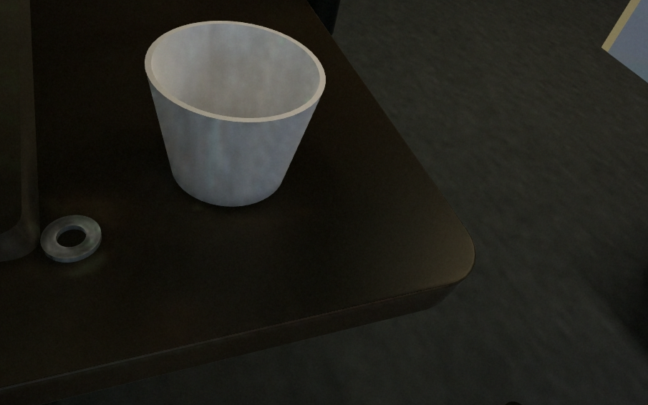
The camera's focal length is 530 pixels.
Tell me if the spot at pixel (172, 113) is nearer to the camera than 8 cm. No.
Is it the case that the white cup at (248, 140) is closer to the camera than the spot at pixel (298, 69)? Yes.
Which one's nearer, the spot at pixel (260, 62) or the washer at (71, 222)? The washer at (71, 222).
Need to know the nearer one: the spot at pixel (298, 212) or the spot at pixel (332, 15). The spot at pixel (298, 212).
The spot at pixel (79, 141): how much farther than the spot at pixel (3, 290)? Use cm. 4.8 cm.
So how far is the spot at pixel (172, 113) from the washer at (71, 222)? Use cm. 5.1 cm.
